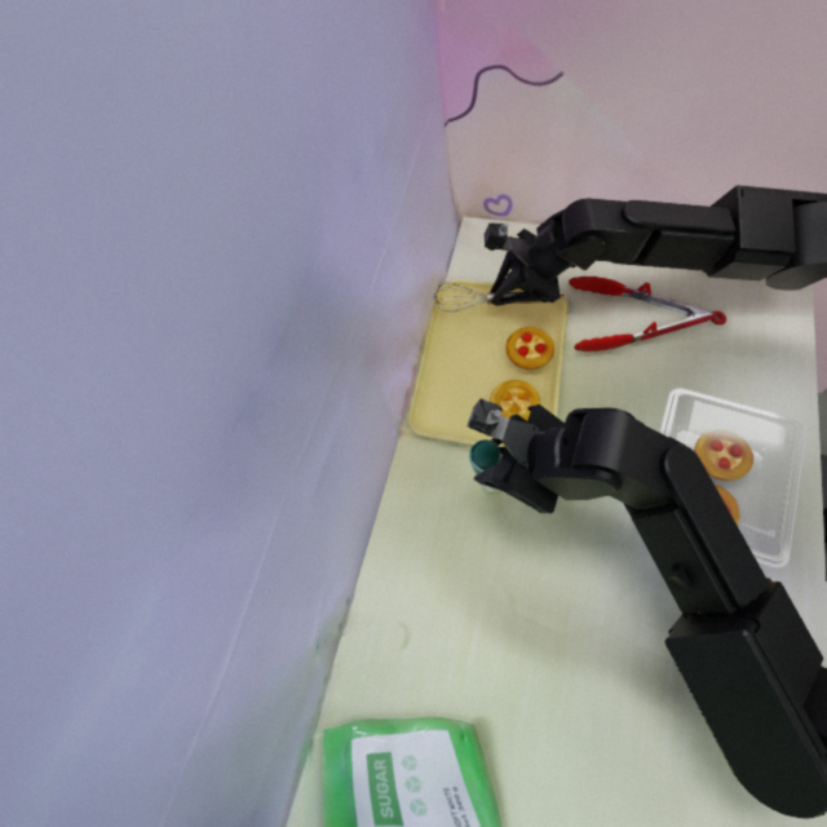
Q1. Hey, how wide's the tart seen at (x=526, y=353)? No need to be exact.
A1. 7cm

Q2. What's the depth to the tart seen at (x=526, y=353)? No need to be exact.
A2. 90cm

